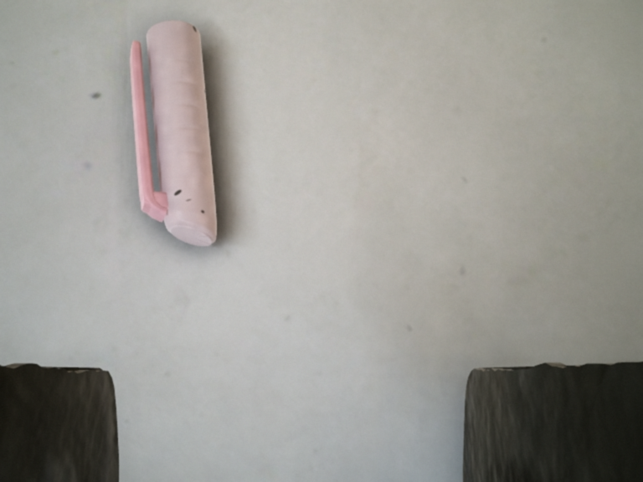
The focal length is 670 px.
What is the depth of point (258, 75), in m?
0.177
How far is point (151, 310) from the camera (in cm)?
15.8
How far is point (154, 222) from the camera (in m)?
0.164
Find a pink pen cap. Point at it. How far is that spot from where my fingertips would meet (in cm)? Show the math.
Where the fingertips would meet: at (290, 428), depth ≈ 7.9 cm
Pink pen cap: at (182, 71), depth ≈ 16.1 cm
Ahead = object depth − fingertip depth = 16.1 − 7.9 = 8.2 cm
Right of the fingertips ≈ -3.0 cm
Down from the fingertips ≈ -6.3 cm
Distance = √(ahead² + right² + down²) = √(8.2² + (-3.0)² + (-6.3)²) = 10.8 cm
